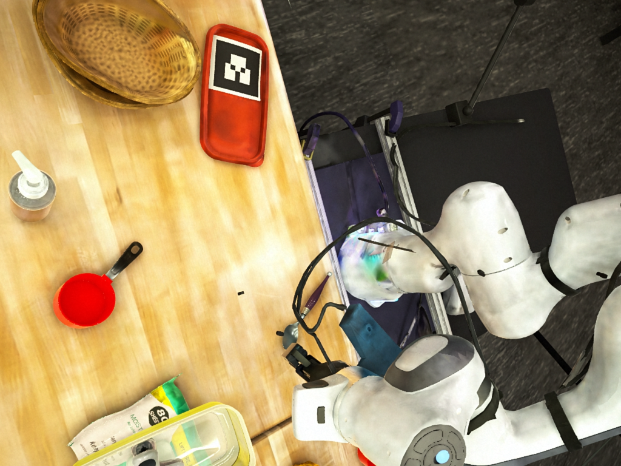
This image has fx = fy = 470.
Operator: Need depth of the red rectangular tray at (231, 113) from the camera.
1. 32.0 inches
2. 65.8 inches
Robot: 1
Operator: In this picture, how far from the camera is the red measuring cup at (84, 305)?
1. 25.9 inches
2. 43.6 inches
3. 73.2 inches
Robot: 1
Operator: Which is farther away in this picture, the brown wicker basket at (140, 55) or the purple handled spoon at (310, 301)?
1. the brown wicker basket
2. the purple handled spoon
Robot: 2
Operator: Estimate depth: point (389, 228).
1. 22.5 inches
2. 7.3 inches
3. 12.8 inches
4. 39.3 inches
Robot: 4
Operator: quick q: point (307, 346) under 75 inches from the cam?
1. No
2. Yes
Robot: 2
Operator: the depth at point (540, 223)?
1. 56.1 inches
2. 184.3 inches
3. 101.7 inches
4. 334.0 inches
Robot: 1
